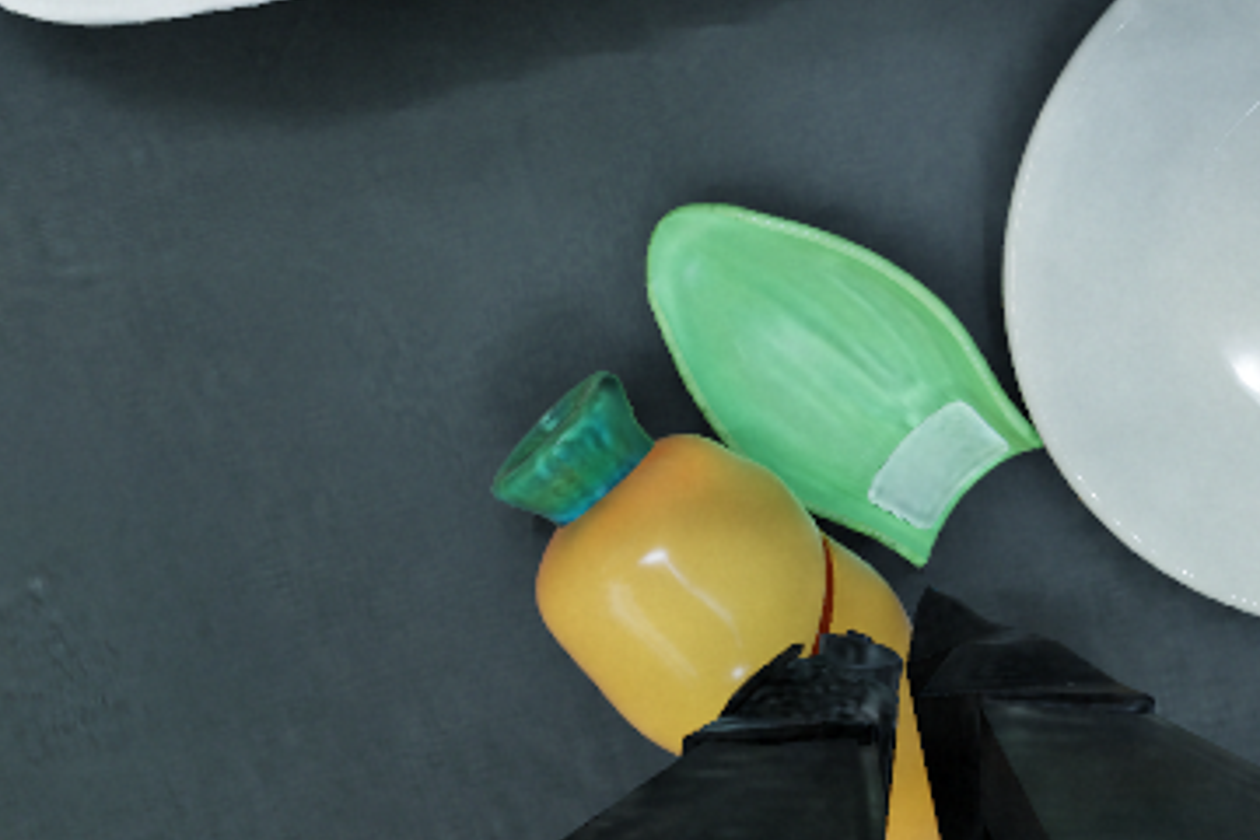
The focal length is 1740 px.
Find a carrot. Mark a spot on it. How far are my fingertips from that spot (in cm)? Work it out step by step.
Where the fingertips would meet: pixel (900, 641), depth ≈ 14.8 cm
Carrot: pixel (694, 568), depth ≈ 21.2 cm
Ahead = object depth - fingertip depth = 21.2 - 14.8 = 6.4 cm
Right of the fingertips ≈ -2.0 cm
Down from the fingertips ≈ -0.2 cm
Distance = sqrt(ahead^2 + right^2 + down^2) = sqrt(6.4^2 + (-2.0)^2 + (-0.2)^2) = 6.7 cm
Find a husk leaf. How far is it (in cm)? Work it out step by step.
Location: (845, 386)
Opposite edges: (669, 210), (958, 500)
Span in pixels = sqrt((958 - 669)^2 + (500 - 210)^2) = 409 px
Actual span ≈ 5.6 cm
Distance from the camera = focal length * actual span / span in pixels = 1740 * 5.6 / 409 = 23.8 cm
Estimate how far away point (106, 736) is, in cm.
26.2
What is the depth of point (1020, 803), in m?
0.10
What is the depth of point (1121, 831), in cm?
9.4
